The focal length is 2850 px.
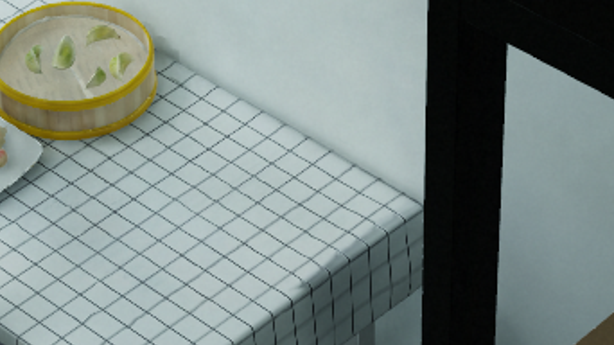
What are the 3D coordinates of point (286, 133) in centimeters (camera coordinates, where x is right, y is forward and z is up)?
(-3.1, 433.3, 5.9)

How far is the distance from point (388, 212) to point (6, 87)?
619 millimetres

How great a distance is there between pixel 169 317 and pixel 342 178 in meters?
0.385

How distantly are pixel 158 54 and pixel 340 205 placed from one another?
46.1 cm

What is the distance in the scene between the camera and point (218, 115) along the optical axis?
437.3cm

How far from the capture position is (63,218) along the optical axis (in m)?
4.195

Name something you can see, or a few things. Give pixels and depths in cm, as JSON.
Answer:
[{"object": "round steamer basket", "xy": [17, 106], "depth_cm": 432.3}]

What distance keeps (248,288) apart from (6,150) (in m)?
0.482

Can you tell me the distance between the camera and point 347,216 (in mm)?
4189

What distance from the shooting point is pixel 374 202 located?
4212 mm

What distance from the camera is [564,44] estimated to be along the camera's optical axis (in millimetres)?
2567

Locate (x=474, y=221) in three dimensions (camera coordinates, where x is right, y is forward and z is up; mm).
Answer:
(167, 2842, -49)

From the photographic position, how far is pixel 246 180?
4254 mm

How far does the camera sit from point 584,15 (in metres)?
2.572

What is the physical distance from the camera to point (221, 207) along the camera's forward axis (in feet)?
13.807
